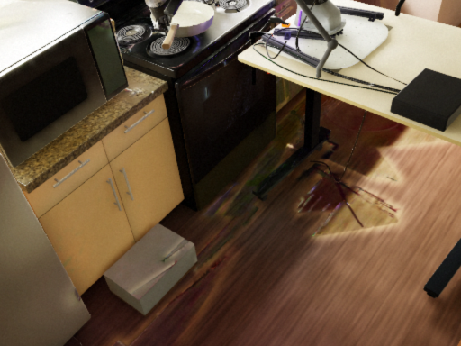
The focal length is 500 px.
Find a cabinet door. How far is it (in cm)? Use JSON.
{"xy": [140, 166], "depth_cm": 230.9}
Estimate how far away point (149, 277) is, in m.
2.31
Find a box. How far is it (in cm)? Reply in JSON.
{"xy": [156, 273], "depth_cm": 232.2}
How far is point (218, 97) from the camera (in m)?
2.40
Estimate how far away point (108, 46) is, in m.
1.97
